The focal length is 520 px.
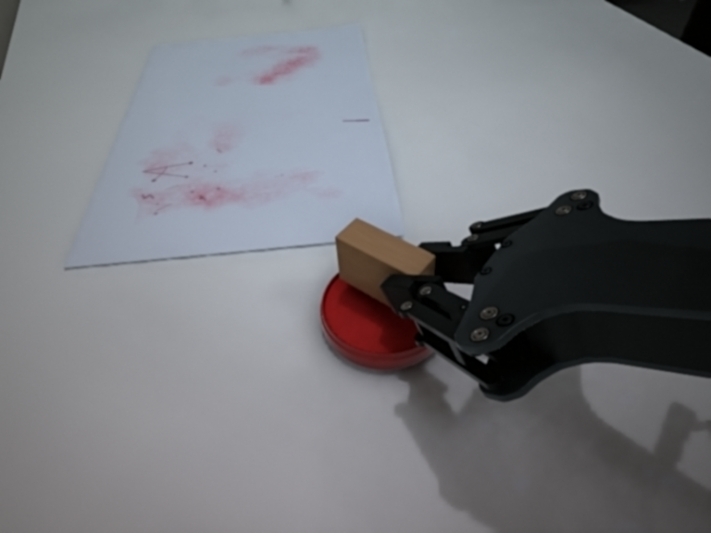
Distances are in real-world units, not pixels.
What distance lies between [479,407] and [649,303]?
0.365 feet

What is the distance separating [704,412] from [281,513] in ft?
0.61

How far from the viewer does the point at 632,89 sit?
1.361 ft

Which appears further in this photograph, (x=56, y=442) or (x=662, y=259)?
(x=56, y=442)

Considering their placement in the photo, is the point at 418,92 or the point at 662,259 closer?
the point at 662,259

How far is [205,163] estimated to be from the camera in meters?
0.37

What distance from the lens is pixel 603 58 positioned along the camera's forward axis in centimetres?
45.1

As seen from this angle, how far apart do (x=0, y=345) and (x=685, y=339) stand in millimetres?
304

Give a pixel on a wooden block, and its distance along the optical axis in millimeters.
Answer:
(379, 259), 230 millimeters

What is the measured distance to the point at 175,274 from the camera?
30.0 centimetres

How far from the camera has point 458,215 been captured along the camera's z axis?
1.061 feet

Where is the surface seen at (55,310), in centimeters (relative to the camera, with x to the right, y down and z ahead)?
(-16.5, 2.4, 28.6)

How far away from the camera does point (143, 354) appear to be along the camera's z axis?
0.864 ft

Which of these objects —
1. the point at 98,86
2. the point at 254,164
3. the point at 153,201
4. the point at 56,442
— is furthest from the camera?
the point at 98,86

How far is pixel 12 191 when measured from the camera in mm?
362

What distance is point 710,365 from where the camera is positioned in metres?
0.14

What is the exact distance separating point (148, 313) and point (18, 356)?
0.07 metres

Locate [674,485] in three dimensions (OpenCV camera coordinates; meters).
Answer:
(0.127, 0.087, 0.208)
